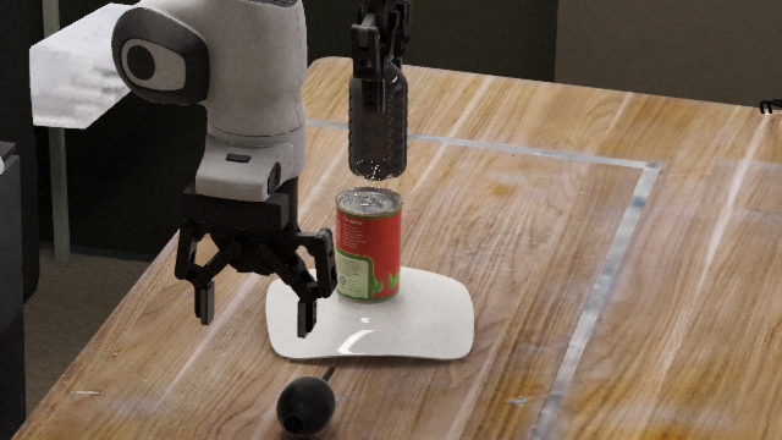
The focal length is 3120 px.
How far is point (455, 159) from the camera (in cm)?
356.9
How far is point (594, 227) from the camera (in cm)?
340.4
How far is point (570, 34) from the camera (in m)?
4.949
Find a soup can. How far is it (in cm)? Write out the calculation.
Pixel: (372, 225)
Edges: (369, 187), (369, 304)
Size in the image = 304 - 187 = 117 px
Physical size ≈ 12.0 cm
Depth = focal length · physical size / size in the image = 3120 · 12.0 / 117 = 320.0 cm
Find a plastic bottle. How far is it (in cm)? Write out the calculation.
Pixel: (379, 133)
Edges: (349, 117), (406, 117)
Size in the image = 406 - 349 = 57 px
Physical size ≈ 5.7 cm
Depth = focal length · physical size / size in the image = 3120 · 5.7 / 57 = 312.0 cm
